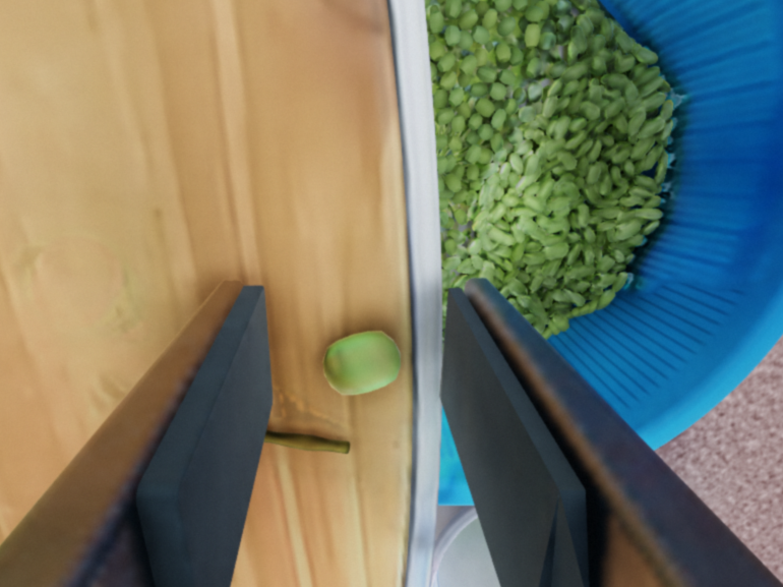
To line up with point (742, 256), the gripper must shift right.
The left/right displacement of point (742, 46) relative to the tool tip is two hundred thirty-eight millimetres to the right.
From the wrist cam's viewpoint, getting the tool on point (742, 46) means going up.
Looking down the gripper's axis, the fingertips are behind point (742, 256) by two hundred thirteen millimetres.
